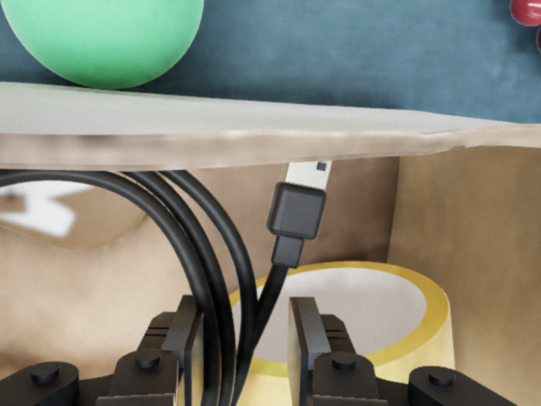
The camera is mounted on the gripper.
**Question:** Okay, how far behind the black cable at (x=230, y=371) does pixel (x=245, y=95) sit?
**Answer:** 3.4 inches

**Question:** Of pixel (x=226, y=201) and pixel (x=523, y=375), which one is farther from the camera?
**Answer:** pixel (x=226, y=201)

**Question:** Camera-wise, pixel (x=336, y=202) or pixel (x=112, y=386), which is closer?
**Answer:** pixel (x=112, y=386)

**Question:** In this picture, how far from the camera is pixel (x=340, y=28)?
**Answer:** 9.7 inches

